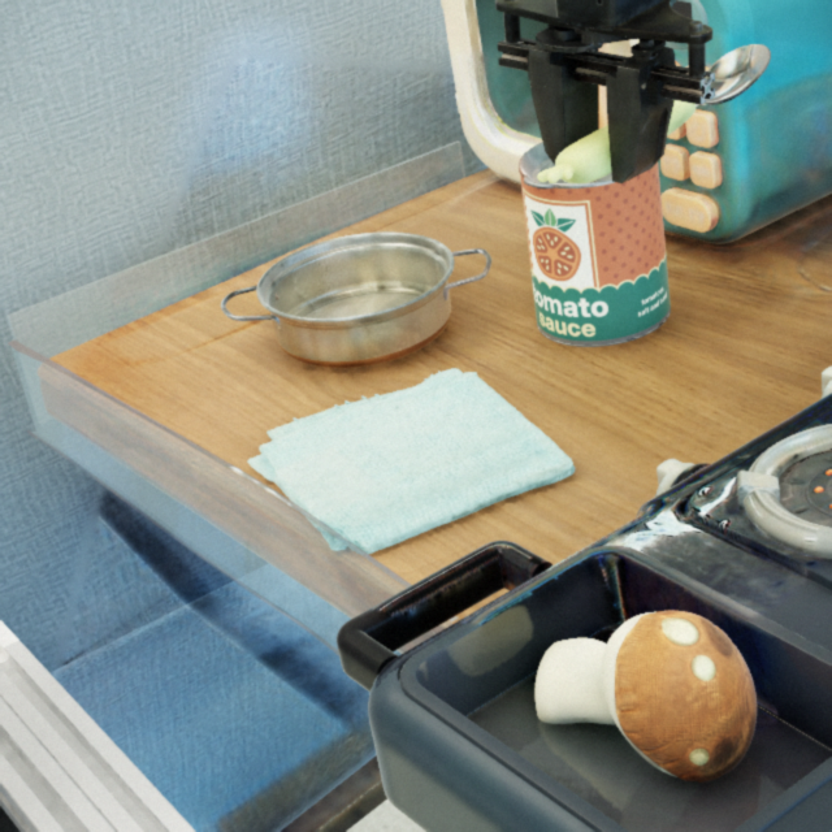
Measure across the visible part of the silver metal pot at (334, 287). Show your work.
Physical size ~ 11.4 cm
Opposite edges: (256, 321), (486, 275)
Apparent size = sqrt((486 - 256)**2 + (321 - 275)**2) = 235 px
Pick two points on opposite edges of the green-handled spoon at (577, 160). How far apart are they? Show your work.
Physical size ~ 1.8 cm
Opposite edges: (569, 145), (589, 181)
Apparent size = sqrt((589 - 569)**2 + (181 - 145)**2) = 41 px
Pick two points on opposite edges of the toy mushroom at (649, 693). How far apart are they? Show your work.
Physical size ~ 4.3 cm
Opposite edges: (629, 742), (683, 611)
Apparent size = sqrt((683 - 629)**2 + (742 - 611)**2) = 142 px
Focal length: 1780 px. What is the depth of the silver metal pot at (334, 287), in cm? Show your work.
Depth = focal length * physical size / apparent size = 1780 * 11.4 / 235 = 86.3 cm
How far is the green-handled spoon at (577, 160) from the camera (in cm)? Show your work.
Depth = focal length * physical size / apparent size = 1780 * 1.8 / 41 = 78.1 cm
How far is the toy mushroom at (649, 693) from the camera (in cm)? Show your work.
Depth = focal length * physical size / apparent size = 1780 * 4.3 / 142 = 53.9 cm
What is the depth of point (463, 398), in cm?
79.9
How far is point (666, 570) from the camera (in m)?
0.594
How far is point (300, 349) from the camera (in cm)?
85.8
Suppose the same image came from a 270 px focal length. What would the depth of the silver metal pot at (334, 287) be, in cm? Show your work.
Depth = focal length * physical size / apparent size = 270 * 11.4 / 235 = 13.1 cm
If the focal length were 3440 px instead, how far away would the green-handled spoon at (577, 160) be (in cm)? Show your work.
Depth = focal length * physical size / apparent size = 3440 * 1.8 / 41 = 151.0 cm
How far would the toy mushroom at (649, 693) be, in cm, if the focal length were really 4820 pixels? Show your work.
Depth = focal length * physical size / apparent size = 4820 * 4.3 / 142 = 146.0 cm
